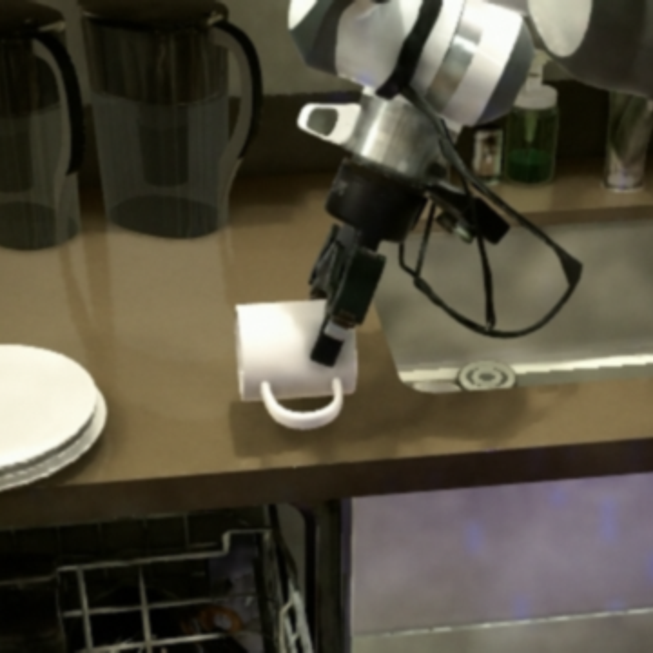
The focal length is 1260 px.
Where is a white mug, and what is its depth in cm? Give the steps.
Position in the image: (276, 367)
Endpoints: (293, 301), (301, 429)
Size in pixels = √((301 - 293)² + (429 - 301)²) = 128 px
Actual size ≈ 11.2 cm
Distance from the camera = focal length · actual size / size in pixels = 1260 · 11.2 / 128 = 110.2 cm
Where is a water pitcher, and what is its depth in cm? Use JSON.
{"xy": [9, 149], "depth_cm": 136.3}
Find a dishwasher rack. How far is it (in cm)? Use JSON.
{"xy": [24, 601], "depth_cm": 120.5}
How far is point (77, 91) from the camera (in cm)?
131.2
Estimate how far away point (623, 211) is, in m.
1.528
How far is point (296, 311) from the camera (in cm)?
105.4
